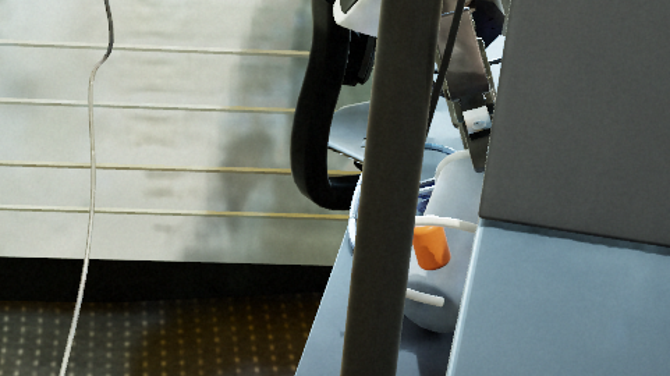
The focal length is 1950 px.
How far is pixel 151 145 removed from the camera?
2.412 meters

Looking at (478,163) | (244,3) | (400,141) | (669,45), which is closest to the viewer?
(400,141)

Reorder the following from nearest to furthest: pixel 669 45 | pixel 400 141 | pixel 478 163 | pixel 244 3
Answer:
pixel 400 141
pixel 669 45
pixel 478 163
pixel 244 3

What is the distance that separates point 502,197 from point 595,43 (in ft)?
0.344

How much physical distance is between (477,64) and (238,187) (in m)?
1.184

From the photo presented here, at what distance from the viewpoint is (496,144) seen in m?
1.149

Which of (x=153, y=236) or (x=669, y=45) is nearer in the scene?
(x=669, y=45)

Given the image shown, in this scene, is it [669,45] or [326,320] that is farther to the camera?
[326,320]

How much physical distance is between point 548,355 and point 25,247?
4.952ft

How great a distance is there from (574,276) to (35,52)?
1.334 meters

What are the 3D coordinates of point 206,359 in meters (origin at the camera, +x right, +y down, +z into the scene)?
(-0.167, 0.224, 2.527)

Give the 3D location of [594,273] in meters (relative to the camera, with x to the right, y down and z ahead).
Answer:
(0.148, 0.049, 1.121)

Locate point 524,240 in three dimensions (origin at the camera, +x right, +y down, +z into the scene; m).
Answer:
(0.111, 0.031, 1.149)

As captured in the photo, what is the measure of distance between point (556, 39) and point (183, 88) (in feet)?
4.211

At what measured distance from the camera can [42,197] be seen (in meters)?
2.429

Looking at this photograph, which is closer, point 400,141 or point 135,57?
point 400,141

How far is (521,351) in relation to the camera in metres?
1.038

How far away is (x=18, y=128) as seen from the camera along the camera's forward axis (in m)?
2.381

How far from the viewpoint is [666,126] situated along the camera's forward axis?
1136 mm

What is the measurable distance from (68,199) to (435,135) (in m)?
0.955

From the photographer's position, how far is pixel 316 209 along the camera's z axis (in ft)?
8.142

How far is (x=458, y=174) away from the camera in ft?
4.338

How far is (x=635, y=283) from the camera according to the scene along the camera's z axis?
111.6 centimetres
